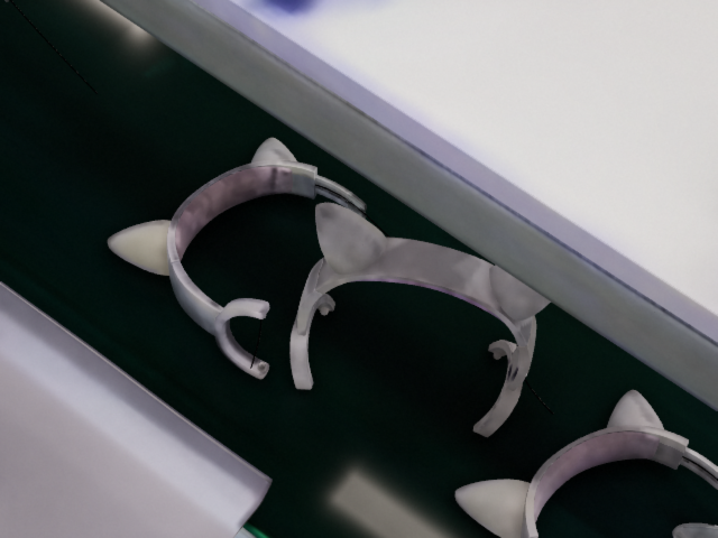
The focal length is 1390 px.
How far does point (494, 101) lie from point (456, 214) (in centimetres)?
4.6

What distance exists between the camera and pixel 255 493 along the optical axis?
875 millimetres

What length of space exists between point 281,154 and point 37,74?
20.5 centimetres

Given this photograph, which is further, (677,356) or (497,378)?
(497,378)

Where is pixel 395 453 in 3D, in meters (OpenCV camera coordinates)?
(0.024, 0.123, 0.928)

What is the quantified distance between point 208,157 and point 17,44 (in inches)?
7.09

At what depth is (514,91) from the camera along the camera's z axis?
1.764ft

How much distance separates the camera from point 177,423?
2.888ft

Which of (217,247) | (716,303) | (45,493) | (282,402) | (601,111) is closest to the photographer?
(716,303)

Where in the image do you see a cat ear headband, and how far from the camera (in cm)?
[505,508], 88.8 cm

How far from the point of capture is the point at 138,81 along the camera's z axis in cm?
107.7

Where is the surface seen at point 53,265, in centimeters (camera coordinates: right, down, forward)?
(-21.3, -0.3, 97.1)

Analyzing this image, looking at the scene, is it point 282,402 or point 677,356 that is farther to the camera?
point 282,402

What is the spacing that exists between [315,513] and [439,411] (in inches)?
4.58

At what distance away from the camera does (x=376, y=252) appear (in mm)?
860

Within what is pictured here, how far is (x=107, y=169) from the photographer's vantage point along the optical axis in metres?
1.02

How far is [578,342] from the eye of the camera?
39.39 inches

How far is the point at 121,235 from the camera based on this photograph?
973 millimetres
